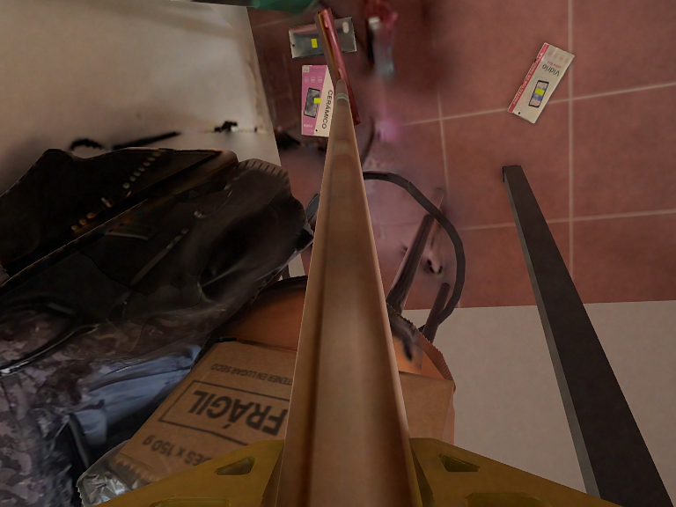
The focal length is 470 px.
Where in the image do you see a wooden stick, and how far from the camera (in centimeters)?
[345,377], 8.7 centimeters

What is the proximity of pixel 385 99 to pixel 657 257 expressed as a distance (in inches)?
32.58

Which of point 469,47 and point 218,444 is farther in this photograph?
point 469,47

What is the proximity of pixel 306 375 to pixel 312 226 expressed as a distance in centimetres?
137.0

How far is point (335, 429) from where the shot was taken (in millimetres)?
76

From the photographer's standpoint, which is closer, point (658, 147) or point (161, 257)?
point (161, 257)

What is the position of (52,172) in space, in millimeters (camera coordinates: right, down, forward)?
(-352, -99, 583)

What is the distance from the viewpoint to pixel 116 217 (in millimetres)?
586

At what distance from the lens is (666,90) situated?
3.607 feet

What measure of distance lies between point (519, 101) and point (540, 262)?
66.1 centimetres

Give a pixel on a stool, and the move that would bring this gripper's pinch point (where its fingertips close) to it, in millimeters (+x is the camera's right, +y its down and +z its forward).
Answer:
(422, 355), offset (121, 108, 598)

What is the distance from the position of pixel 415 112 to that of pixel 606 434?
1.023 metres

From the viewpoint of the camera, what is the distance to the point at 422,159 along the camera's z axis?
129.7cm

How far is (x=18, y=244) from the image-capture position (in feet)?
1.885

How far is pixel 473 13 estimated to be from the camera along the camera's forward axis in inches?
44.72

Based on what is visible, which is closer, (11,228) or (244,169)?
(11,228)

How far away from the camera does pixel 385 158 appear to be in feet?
4.337

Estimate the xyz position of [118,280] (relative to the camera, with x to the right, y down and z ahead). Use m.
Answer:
(-0.249, 0.030, 0.537)

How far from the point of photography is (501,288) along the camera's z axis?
138.4 centimetres
